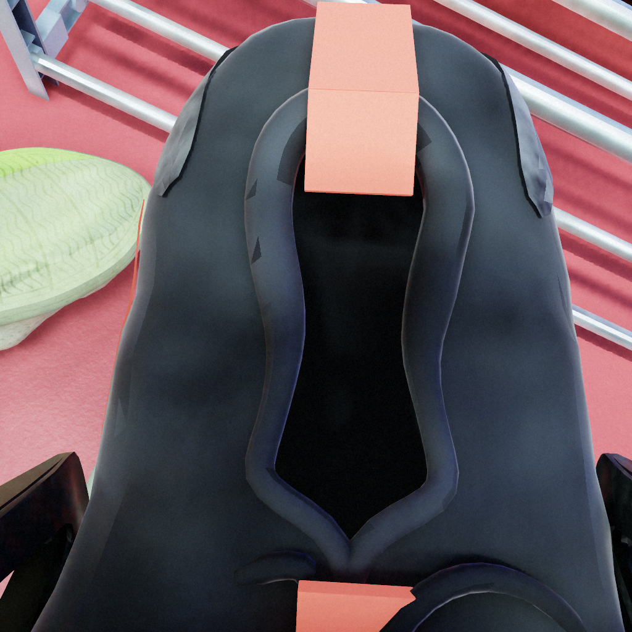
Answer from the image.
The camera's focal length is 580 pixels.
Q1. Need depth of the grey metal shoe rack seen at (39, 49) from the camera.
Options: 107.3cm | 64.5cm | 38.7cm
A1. 38.7cm

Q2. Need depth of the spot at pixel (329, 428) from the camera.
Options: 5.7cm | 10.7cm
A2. 10.7cm

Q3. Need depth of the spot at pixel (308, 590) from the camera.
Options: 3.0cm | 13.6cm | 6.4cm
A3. 6.4cm

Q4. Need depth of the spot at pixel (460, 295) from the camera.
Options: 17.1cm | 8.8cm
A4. 8.8cm

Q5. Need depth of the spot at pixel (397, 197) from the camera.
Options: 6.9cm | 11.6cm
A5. 11.6cm

